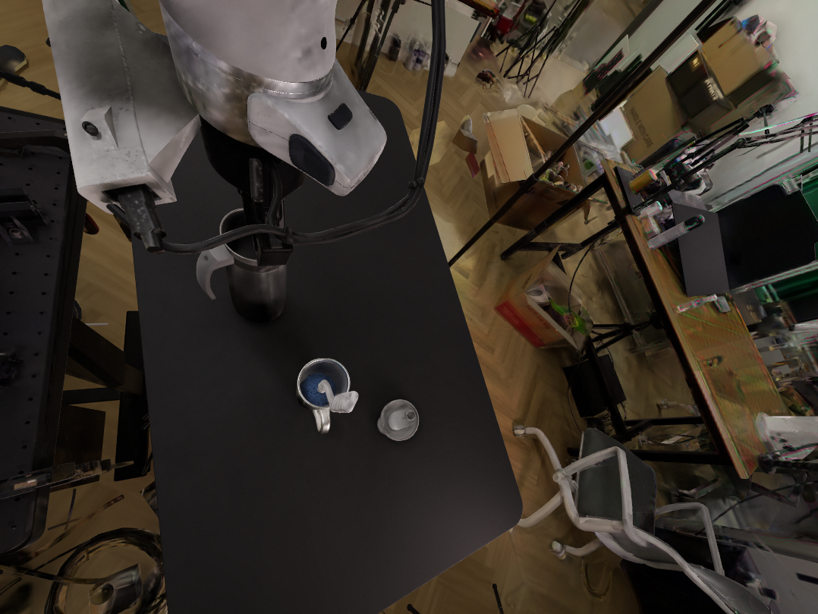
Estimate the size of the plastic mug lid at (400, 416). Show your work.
Physical size: about 8.8 cm
Endpoints: (390, 438), (408, 401)
Size in pixels = sqrt((408 - 390)^2 + (438 - 401)^2) = 41 px
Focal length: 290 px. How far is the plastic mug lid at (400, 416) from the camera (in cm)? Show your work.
Distance = focal length * physical size / size in pixels = 290 * 8.8 / 41 = 62.2 cm
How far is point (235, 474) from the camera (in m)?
0.496
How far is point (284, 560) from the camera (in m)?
0.492
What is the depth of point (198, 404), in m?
0.501
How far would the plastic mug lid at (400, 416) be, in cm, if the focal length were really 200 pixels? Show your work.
Distance = focal length * physical size / size in pixels = 200 * 8.8 / 41 = 42.9 cm
